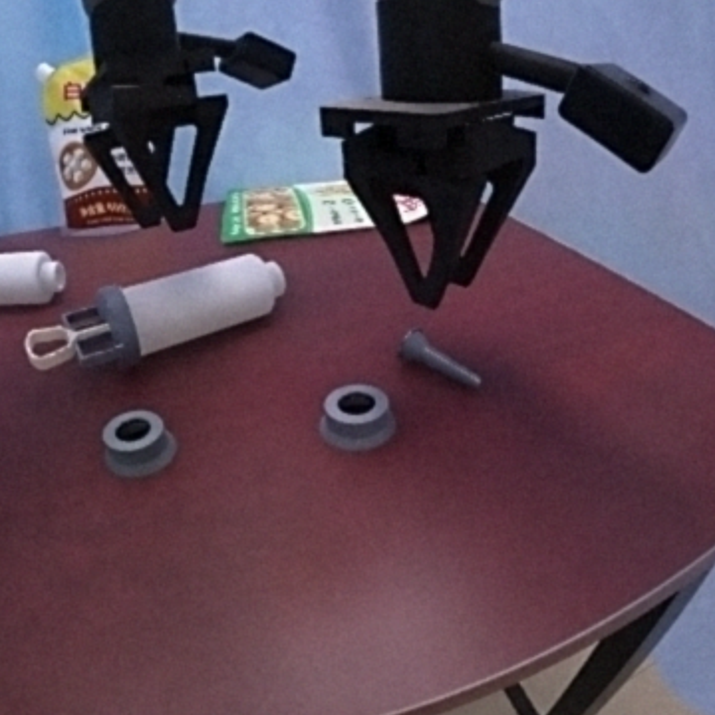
**Question:** Checking: how far is the gray ring coupler at (x=338, y=426) from my camera right now? Round it.
**Answer:** roughly 10 in

**Question:** I need to know which is nearer the camera, the point at (x=130, y=273) or the white syringe barrel at (x=191, y=308).
**Answer:** the white syringe barrel at (x=191, y=308)

**Question:** how far away is the white syringe barrel at (x=191, y=308) from the gray ring coupler at (x=338, y=426)
Round it.
**Answer:** roughly 5 in

**Question:** How big is the depth gap between the point at (x=481, y=356) and the point at (x=505, y=676)? Round it.
**Answer:** roughly 6 in

